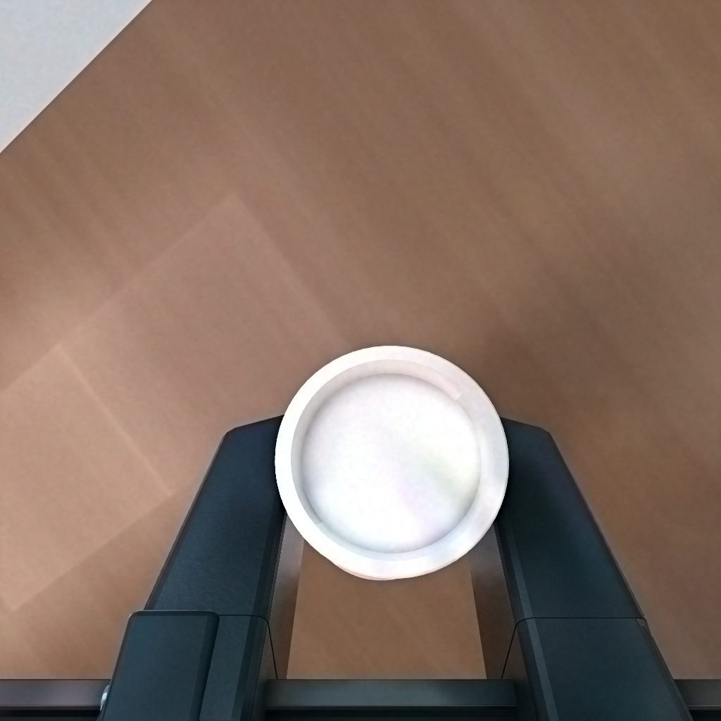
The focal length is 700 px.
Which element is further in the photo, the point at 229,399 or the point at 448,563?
the point at 229,399

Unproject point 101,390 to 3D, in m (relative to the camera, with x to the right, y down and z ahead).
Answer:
(-0.066, 0.008, 0.179)

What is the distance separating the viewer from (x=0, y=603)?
198 millimetres

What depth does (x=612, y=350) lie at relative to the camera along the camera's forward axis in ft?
0.502

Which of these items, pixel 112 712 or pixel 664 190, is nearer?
pixel 112 712

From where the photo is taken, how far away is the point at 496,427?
89 mm

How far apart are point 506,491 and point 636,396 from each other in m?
0.070

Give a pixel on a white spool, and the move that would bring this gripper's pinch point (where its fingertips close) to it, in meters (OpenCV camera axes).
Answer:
(349, 451), offset (-0.005, -0.006, -0.024)

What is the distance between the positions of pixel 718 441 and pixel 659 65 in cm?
8.0

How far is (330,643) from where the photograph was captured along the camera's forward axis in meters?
0.180

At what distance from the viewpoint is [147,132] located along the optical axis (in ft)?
0.540

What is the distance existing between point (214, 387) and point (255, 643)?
99 millimetres

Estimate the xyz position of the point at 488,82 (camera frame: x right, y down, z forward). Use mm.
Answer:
(27, -58, 148)

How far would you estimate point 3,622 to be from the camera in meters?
0.199

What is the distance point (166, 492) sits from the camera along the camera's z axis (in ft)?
0.594

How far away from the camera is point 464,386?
0.091 meters

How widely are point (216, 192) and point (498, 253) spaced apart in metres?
0.066
